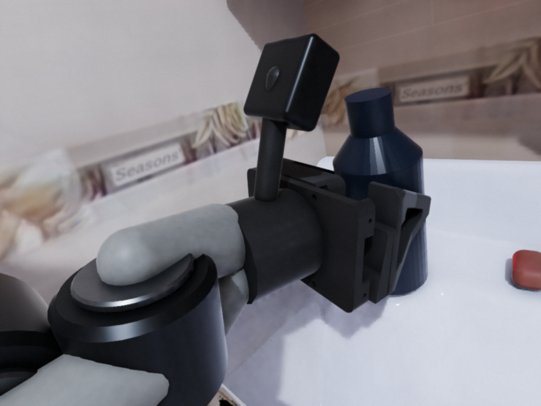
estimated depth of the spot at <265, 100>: 16.1 centimeters
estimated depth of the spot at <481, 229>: 30.6 centimeters
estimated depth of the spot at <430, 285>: 26.9 centimeters
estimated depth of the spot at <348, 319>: 28.6 centimeters
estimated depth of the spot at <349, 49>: 35.9 centimeters
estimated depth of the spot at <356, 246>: 15.7 centimeters
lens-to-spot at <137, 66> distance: 25.6 centimeters
